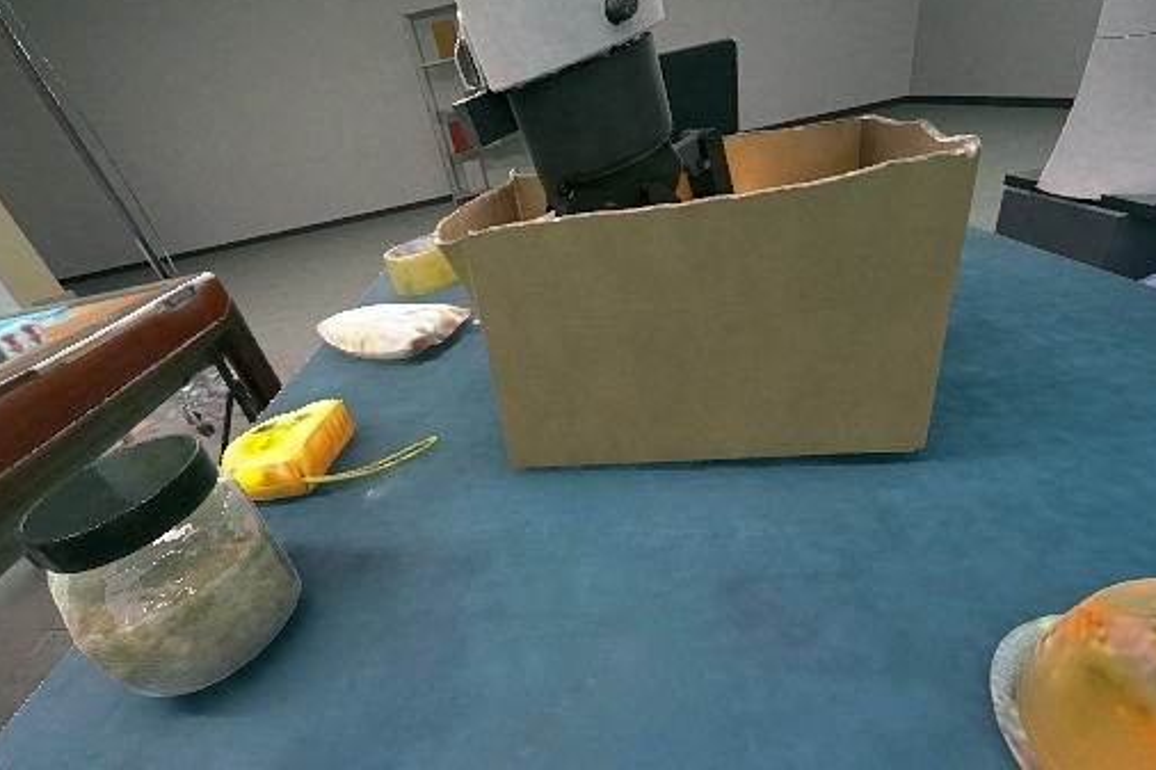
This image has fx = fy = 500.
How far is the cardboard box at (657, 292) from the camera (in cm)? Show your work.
True size ≈ 21.7 cm
Endpoints: (470, 300), (954, 280)
Size in pixels = sqrt((954 - 470)^2 + (300 - 280)^2) = 484 px
Distance from the camera = focal length * true size / size in pixels = 500 * 21.7 / 484 = 22.4 cm
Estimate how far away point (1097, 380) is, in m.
0.290
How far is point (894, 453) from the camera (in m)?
0.273
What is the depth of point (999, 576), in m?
0.205
